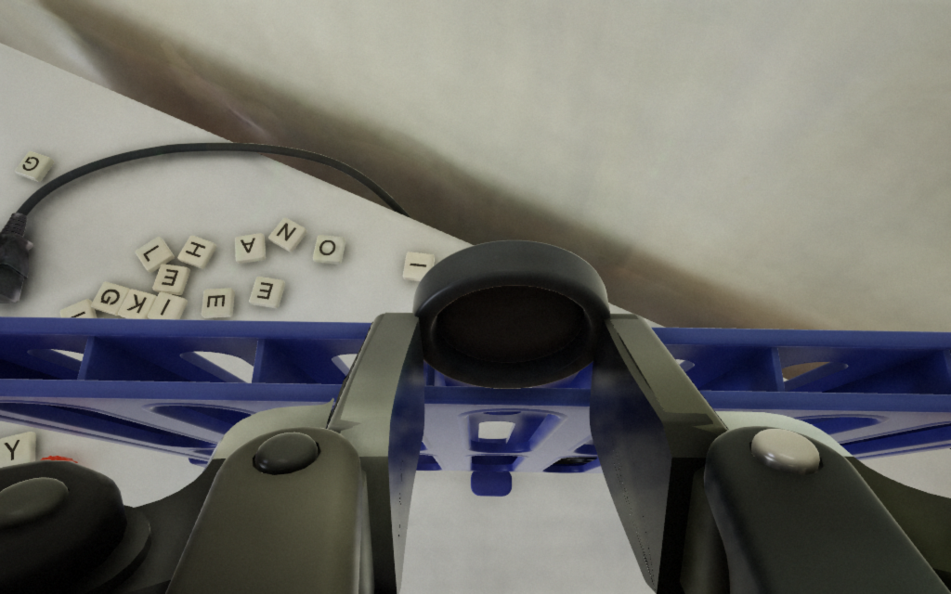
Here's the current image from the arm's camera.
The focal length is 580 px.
[request] How far is the black power cable near (19, 251) from the end effector fingertips?
[reply] I'd put it at 16.6 inches.
